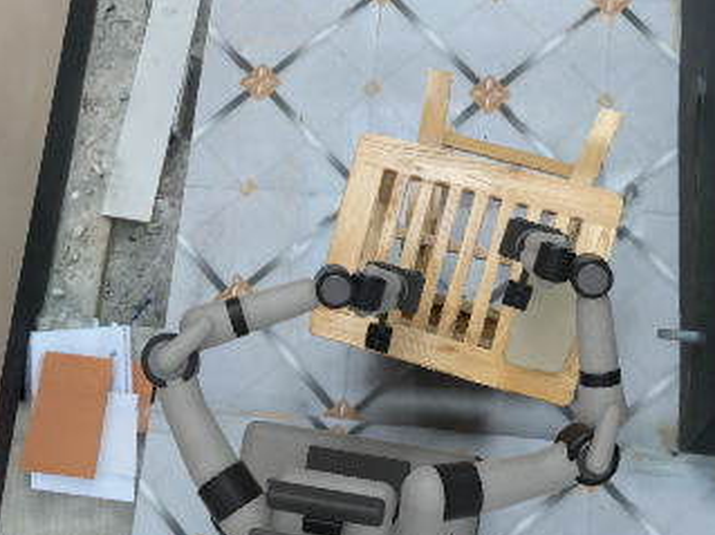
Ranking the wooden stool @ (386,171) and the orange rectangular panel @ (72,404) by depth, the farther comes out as the orange rectangular panel.
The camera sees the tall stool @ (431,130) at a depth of 9.5 ft.
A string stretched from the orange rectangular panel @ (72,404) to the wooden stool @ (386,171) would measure 3.0 ft.
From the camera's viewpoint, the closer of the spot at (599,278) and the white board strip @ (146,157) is the spot at (599,278).
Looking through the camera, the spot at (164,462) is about 10.0 ft away.
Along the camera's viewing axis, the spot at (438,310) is 9.4 ft out.
